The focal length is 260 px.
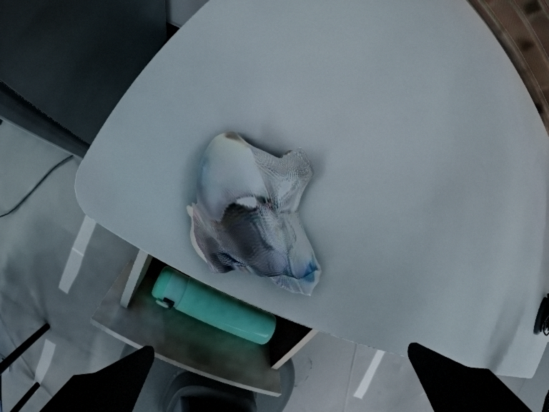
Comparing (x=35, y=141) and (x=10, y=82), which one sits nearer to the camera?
(x=10, y=82)

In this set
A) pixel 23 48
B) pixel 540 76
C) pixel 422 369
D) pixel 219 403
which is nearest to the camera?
pixel 422 369

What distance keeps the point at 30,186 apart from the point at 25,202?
0.063 metres

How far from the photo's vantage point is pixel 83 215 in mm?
746

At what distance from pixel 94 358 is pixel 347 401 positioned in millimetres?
1195

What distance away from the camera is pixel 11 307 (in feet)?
2.024

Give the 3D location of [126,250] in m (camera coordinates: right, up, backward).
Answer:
(-0.506, -0.153, -0.793)

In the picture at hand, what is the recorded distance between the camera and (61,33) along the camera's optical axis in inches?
12.27

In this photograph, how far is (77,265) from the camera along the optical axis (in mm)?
732

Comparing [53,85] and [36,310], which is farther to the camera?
[36,310]

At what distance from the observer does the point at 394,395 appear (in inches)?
45.52

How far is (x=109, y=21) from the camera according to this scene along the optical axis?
43.7 centimetres

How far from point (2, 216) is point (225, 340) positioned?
95.2cm

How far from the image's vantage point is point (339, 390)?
1.038m

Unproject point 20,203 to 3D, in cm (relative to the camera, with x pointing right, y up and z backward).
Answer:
(-93.3, 0.9, -64.6)

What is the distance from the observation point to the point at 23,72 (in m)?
0.276

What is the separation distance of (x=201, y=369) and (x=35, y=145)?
0.974 m
